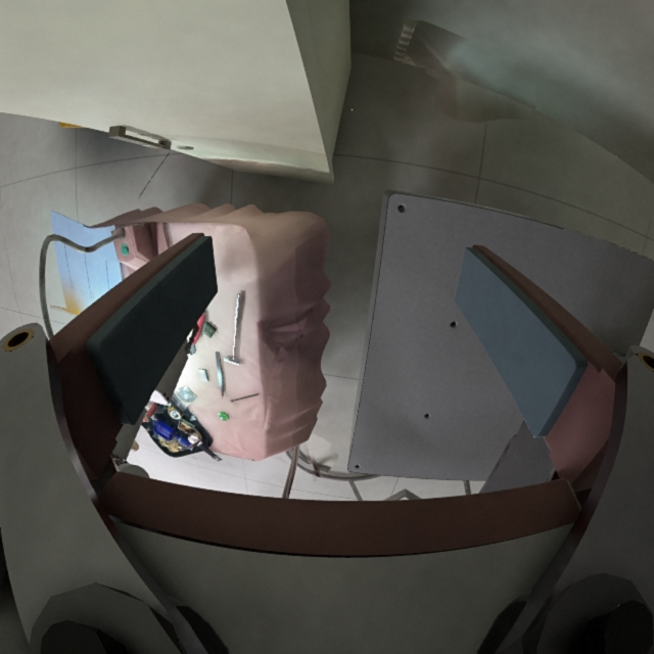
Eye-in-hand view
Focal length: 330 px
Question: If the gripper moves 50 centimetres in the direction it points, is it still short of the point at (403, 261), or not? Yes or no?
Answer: No

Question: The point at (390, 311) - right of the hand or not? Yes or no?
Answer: Yes

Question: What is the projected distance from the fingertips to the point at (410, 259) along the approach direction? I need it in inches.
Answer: ~13.0 inches

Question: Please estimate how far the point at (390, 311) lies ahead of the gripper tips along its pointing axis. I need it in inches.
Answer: ~12.8 inches

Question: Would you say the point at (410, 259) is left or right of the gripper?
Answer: Right

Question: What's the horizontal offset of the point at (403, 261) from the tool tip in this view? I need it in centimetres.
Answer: Right: 9.9 centimetres

